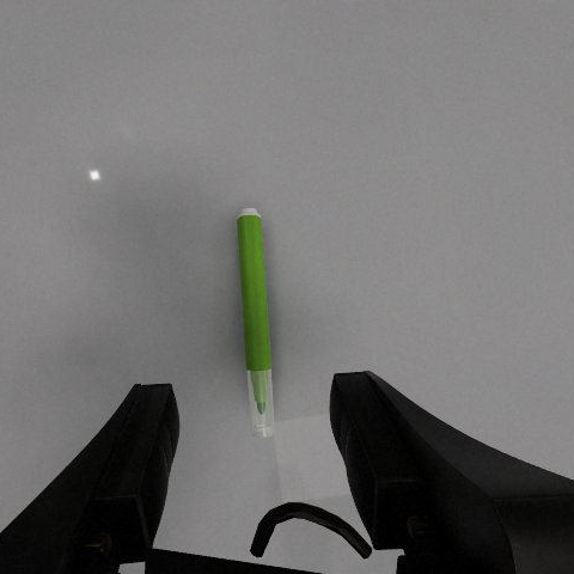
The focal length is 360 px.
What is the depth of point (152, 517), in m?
0.081
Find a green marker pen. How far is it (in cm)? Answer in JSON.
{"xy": [261, 349], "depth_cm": 19.7}
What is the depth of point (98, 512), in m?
0.074
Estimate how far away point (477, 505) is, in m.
0.054
